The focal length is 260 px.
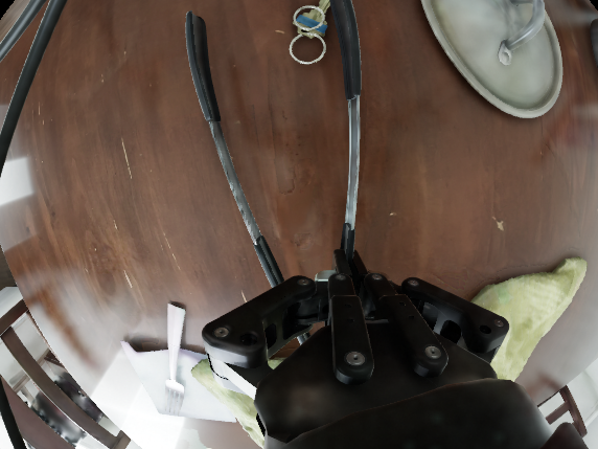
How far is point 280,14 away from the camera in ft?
0.484

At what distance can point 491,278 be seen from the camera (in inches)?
8.52

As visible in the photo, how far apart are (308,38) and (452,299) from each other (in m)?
0.192

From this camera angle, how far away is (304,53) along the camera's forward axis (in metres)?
0.159

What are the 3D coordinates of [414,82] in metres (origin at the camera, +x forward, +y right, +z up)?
(0.163, 0.089, 0.111)

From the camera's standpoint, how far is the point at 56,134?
16.8cm

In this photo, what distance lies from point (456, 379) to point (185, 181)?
0.679 ft

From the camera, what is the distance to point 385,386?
0.061m

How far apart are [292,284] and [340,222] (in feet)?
0.315

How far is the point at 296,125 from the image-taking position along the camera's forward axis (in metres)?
0.176

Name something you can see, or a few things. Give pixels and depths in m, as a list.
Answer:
- fork (178, 320): 0.224 m
- silver lid (493, 52): 0.139 m
- chair (99, 433): 0.319 m
- keys (319, 27): 0.148 m

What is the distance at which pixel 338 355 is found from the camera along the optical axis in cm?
6.8

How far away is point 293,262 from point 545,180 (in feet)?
0.932

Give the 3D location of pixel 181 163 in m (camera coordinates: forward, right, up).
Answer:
(0.183, -0.093, 0.048)

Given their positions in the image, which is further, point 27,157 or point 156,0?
point 27,157

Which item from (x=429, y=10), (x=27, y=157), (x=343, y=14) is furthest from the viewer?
(x=27, y=157)

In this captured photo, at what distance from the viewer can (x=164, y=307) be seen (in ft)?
0.738

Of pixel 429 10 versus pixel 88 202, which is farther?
pixel 88 202
